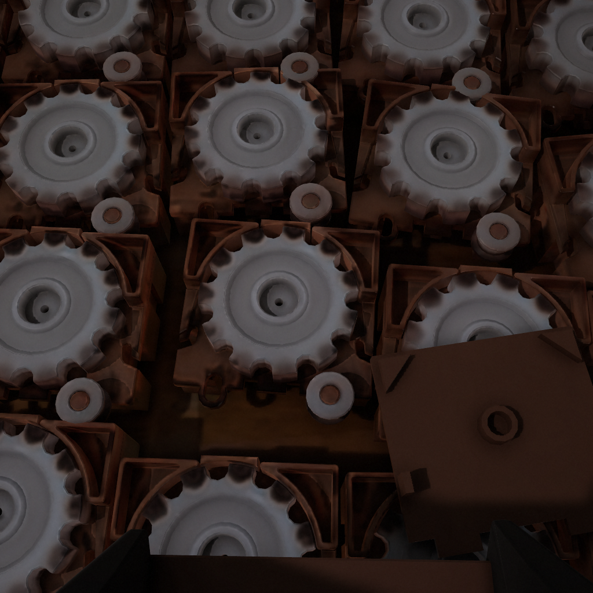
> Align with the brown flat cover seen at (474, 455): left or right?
right
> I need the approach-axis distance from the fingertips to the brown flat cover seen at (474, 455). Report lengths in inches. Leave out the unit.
2.2
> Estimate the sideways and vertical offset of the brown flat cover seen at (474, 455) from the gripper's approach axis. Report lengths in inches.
1.6 right; 0.8 down
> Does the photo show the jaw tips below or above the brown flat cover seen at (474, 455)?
below
